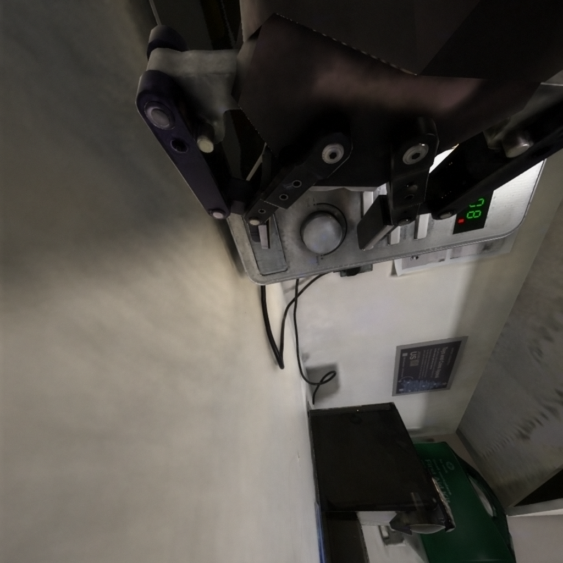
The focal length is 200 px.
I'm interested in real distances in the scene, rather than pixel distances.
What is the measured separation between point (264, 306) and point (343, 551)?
0.571 metres

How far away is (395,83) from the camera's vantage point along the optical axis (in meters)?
0.051

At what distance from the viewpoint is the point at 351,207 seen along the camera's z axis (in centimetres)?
16.0

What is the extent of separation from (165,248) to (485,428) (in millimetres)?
1288

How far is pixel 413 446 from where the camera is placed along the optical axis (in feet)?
1.505

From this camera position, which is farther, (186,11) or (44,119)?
(186,11)

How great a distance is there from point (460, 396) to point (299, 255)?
3.701ft

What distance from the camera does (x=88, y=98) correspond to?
7.7 cm

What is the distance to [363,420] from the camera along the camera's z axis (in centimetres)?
52.1

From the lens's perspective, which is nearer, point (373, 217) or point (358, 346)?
point (373, 217)

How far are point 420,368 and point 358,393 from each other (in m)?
0.260

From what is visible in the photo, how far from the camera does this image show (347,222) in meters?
0.167

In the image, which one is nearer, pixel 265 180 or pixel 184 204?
pixel 265 180

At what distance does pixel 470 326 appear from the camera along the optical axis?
64.8 centimetres

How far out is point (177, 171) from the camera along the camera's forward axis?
130 mm

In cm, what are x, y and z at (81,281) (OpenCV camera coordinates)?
(-6.2, 0.0, 6.2)

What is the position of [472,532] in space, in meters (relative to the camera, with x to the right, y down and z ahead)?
(0.663, 0.871, 0.699)

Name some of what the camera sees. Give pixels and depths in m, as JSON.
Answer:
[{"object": "black power cable", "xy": [281, 366], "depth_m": 0.280}, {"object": "black coffee machine", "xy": [402, 491], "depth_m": 0.408}, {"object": "power cord", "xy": [334, 372], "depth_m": 0.592}]
